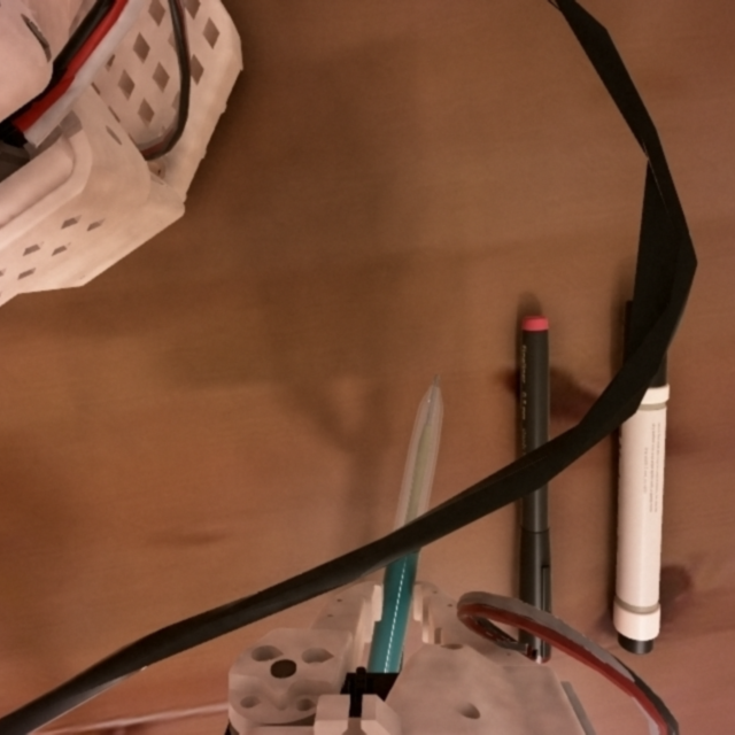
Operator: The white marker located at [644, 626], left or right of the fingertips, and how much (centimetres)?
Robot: right by 11 cm
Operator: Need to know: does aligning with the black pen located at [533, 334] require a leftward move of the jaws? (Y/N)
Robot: N
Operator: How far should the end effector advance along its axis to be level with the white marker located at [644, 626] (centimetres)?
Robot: ~3 cm
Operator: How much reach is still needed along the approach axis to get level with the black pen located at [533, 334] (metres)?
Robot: ~0.02 m
